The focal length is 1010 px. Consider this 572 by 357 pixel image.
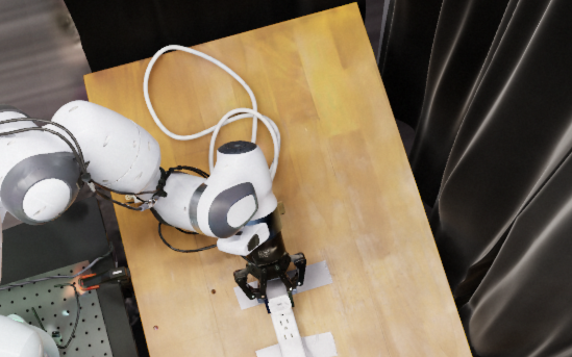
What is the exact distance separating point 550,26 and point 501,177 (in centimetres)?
50.5

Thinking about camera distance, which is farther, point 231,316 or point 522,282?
point 231,316

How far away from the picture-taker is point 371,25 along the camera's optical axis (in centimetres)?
293.5

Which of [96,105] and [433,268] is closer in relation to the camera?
[96,105]

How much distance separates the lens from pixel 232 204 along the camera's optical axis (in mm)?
1675

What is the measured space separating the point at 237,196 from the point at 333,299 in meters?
0.386

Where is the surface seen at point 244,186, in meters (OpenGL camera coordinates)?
(-0.071, -0.014, -1.705)

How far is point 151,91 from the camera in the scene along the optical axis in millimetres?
2092

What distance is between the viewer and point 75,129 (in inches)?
56.24

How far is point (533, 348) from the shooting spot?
1.817 meters

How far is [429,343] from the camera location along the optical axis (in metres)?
1.931

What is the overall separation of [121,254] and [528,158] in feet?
4.943

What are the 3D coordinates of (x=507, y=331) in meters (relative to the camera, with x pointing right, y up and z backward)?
(0.377, -0.260, -1.712)

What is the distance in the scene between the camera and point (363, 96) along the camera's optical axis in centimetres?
207.6

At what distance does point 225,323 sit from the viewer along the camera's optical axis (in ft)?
6.403

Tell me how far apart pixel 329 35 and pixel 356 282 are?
20.69 inches

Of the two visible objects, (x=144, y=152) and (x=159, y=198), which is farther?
(x=159, y=198)
